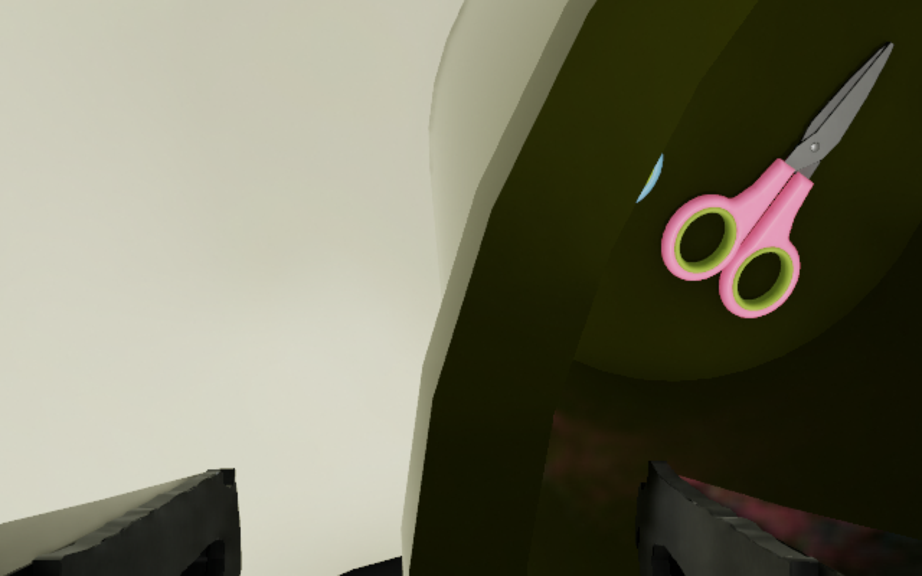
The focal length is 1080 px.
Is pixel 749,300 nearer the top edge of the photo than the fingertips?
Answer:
Yes.
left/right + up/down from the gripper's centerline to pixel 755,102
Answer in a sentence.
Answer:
In the plane at right angles to the fingers, the tool must move to align with pixel 755,102 by 12.0 centimeters right and 1.0 centimeters up.
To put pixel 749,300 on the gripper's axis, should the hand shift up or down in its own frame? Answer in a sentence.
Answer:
In the gripper frame, the vertical direction toward pixel 749,300 is down.
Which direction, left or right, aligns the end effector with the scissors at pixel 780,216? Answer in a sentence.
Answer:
In the photo, the scissors at pixel 780,216 are found to the right of the gripper.
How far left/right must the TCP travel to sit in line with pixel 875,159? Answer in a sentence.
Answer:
The off-center distance of pixel 875,159 from the gripper centerline is 17.3 centimeters right.
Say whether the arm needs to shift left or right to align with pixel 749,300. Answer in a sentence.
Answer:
To grasp pixel 749,300, the jaws have to slide right.
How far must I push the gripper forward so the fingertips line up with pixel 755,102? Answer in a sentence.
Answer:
To be level with pixel 755,102, the gripper must still advance 28.8 centimeters.
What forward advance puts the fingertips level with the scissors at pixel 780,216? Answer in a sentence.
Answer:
Along the gripper's pointing direction, the scissors at pixel 780,216 lie ahead of the fingertips by 28.1 centimeters.
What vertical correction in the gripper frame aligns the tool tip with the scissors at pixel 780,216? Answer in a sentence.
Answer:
In the gripper's own frame, the vertical correction needed to align with the scissors at pixel 780,216 is 3.5 centimeters down.
